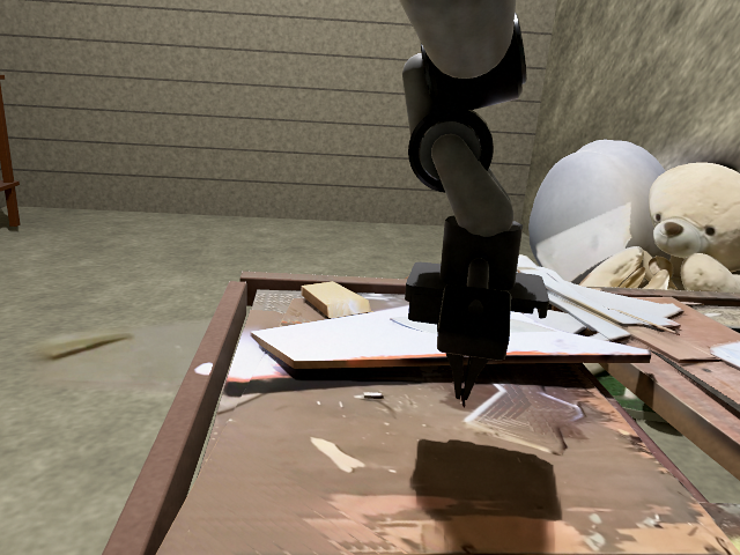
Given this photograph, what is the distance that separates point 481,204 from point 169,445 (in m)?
0.301

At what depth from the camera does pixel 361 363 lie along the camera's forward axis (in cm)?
57.2

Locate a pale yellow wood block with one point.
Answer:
(337, 301)

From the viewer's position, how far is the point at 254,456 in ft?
1.461

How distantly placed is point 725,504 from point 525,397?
17.9 cm

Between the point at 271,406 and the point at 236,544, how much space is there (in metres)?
0.167

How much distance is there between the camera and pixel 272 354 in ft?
2.019

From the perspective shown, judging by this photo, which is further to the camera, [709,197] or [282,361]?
[709,197]

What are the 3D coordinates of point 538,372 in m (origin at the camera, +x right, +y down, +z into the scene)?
(0.183, 0.104, 0.618)

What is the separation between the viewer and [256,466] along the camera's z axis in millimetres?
433

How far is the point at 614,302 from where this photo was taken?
78.8 centimetres

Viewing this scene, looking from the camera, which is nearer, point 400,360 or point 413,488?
point 413,488

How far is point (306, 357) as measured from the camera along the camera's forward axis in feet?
1.878

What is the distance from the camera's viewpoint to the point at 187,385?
520mm

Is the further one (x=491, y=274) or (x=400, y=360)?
(x=400, y=360)

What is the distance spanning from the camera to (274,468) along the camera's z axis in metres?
0.432

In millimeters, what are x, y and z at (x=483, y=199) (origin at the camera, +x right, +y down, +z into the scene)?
(77, -53, 381)

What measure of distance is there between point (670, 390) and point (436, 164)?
0.377m
